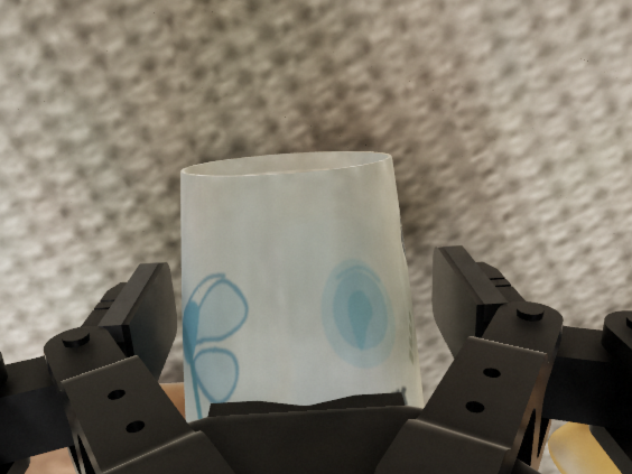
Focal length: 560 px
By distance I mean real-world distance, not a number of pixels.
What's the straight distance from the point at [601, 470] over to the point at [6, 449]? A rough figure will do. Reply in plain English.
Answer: About 14 centimeters, straight-line.
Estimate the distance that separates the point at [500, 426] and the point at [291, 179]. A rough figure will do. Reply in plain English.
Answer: Approximately 6 centimeters.
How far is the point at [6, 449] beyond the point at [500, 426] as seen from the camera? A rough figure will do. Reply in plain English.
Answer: by 3 centimeters
